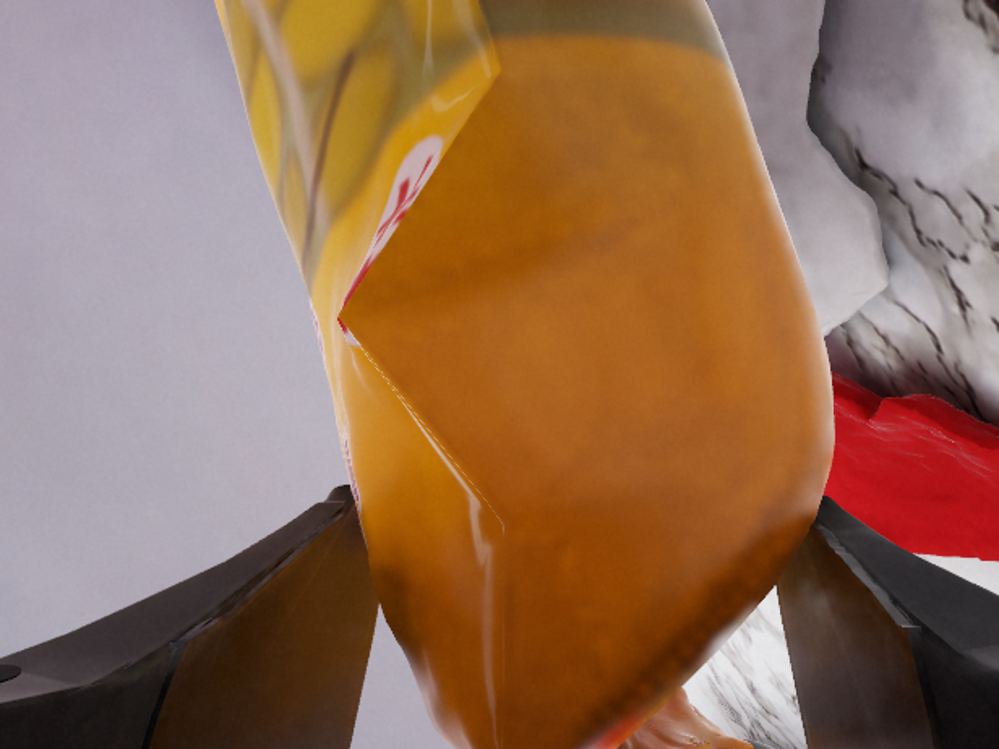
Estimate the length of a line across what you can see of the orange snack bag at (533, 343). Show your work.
Actual size ≈ 6.5 cm
Opposite edges: (332, 398), (802, 271)
Size in the image = √((802 - 332)² + (398 - 271)²) = 487 px
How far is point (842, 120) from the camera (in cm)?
20.9
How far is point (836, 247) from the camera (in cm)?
22.2
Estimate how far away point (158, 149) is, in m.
0.464
